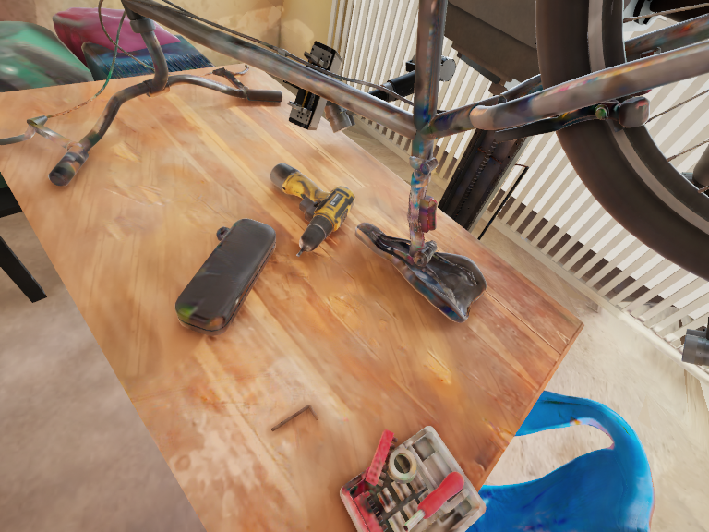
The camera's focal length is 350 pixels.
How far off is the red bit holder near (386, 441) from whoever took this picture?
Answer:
Somewhere near 18.0 inches.
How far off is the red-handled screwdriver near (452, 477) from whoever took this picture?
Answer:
Somewhere near 17.6 inches.
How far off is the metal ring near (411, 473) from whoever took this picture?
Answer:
Somewhere near 17.2 inches.
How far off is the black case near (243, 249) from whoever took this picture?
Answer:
Somewhere near 23.5 inches.
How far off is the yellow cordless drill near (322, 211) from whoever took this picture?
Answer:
Somewhere near 27.1 inches.
